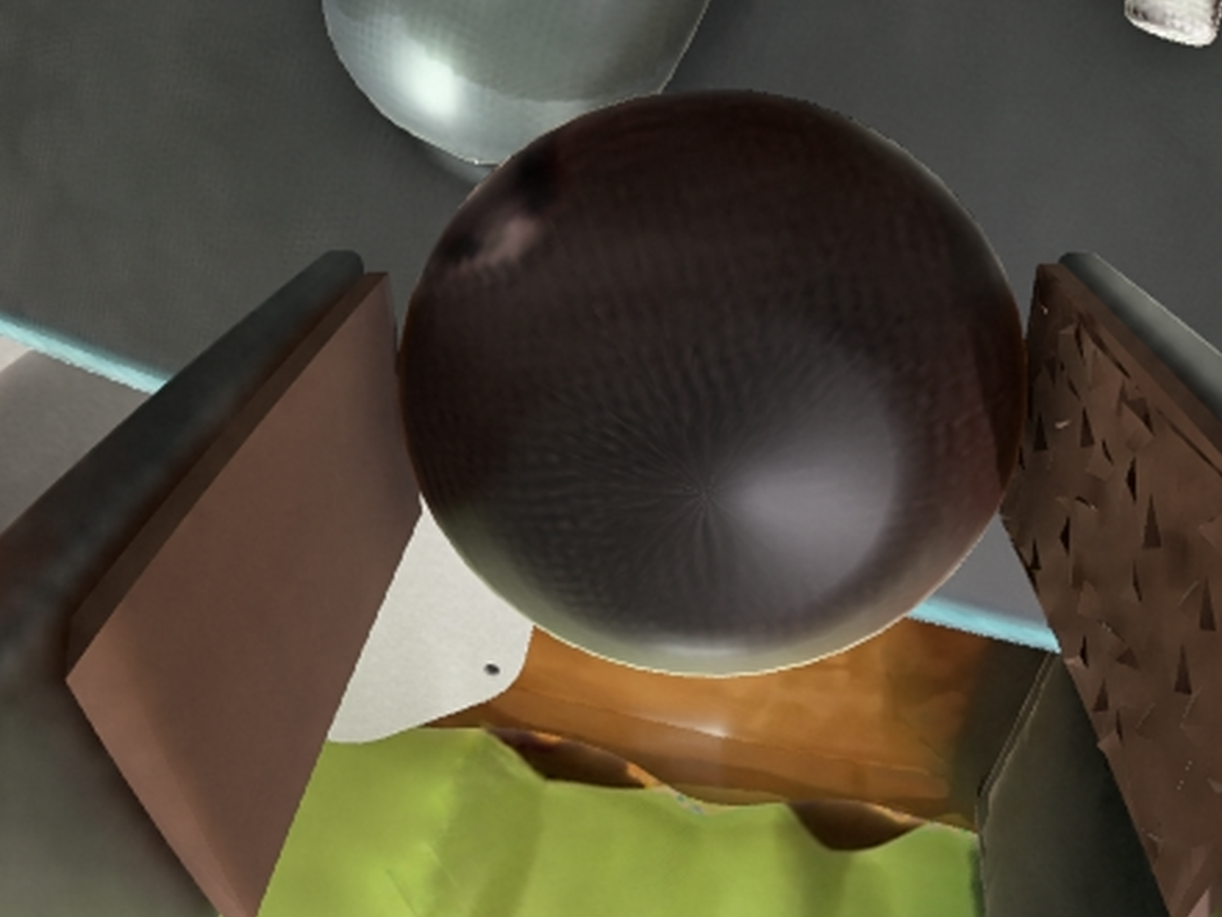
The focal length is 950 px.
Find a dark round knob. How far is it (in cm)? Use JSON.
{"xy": [656, 284], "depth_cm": 6.5}
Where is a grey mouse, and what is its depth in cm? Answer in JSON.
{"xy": [515, 12], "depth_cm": 12.3}
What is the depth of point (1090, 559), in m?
0.064
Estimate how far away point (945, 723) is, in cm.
118.4
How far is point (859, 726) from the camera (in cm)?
118.8
